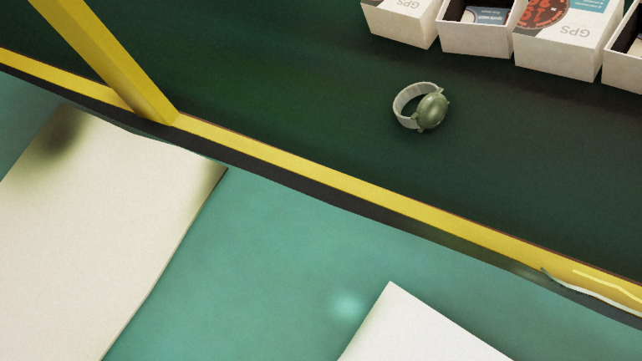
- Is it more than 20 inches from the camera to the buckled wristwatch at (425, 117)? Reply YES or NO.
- YES
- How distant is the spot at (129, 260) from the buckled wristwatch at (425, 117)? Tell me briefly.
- Around 17.4 inches.
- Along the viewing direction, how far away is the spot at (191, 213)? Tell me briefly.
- 33.1 inches from the camera.
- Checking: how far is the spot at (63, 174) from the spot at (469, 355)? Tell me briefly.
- About 27.1 inches, straight-line.
